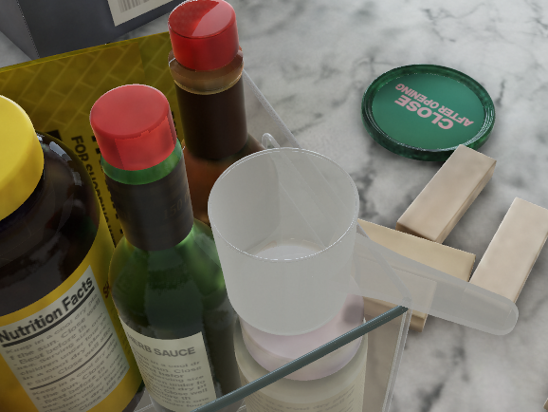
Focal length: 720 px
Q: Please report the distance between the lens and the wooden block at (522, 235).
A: 390 millimetres.
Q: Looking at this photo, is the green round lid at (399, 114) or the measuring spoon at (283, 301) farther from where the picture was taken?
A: The green round lid.
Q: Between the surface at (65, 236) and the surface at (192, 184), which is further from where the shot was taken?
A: The surface at (192, 184).
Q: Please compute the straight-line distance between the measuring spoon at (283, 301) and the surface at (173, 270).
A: 45 millimetres.
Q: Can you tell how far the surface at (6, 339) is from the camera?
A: 252 millimetres.
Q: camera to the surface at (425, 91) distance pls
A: 484 millimetres.
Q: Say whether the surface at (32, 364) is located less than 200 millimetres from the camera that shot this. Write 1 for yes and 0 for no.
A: 0
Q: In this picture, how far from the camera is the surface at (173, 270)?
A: 254 millimetres.
